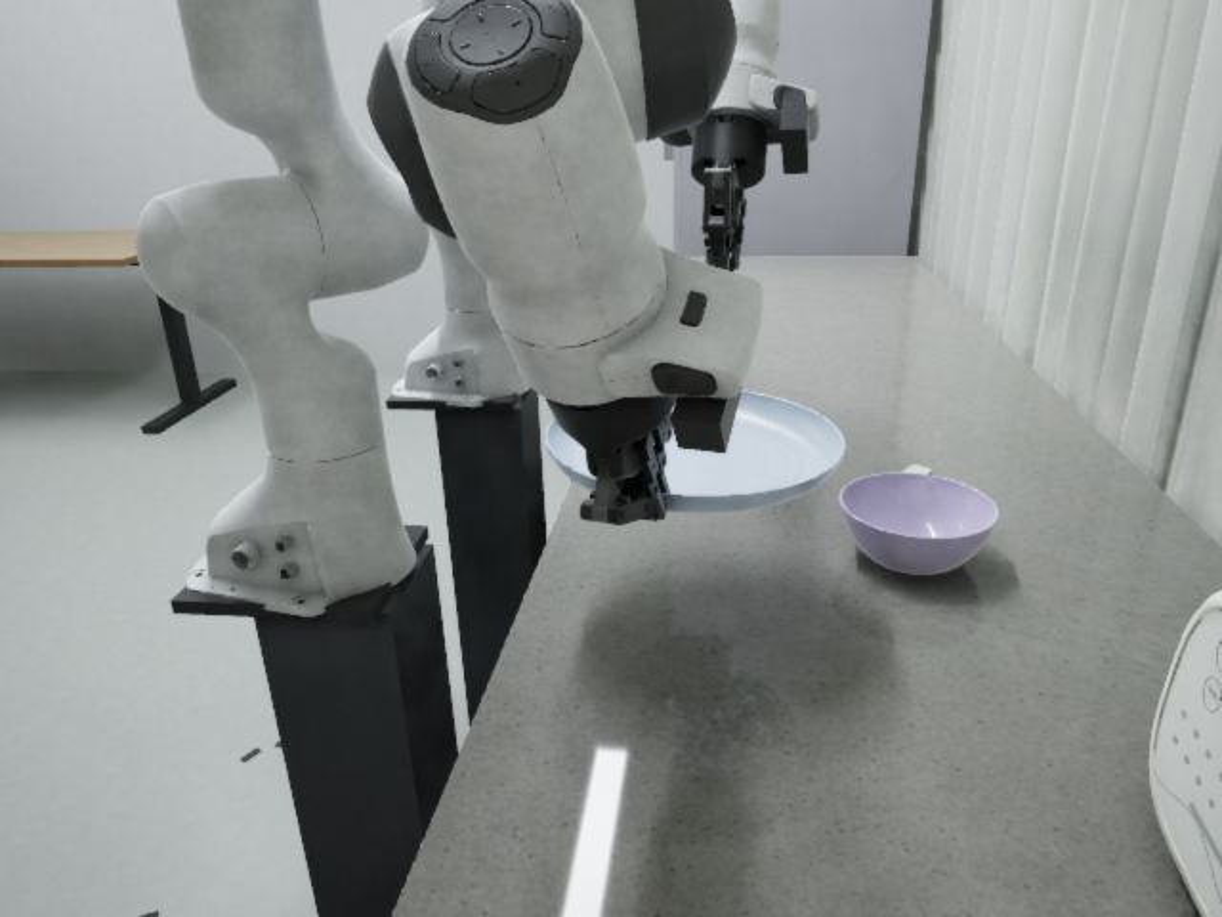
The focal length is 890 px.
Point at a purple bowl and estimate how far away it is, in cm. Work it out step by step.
Pixel: (942, 526)
Endpoints: (846, 523), (994, 523)
Size in pixels = 994 - 846 = 148 px
Actual size ≈ 12.8 cm
Distance from the camera = focal length × actual size / size in pixels = 890 × 12.8 / 148 = 77.0 cm
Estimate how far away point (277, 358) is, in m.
0.768
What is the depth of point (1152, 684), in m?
0.643
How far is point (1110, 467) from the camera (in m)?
0.997
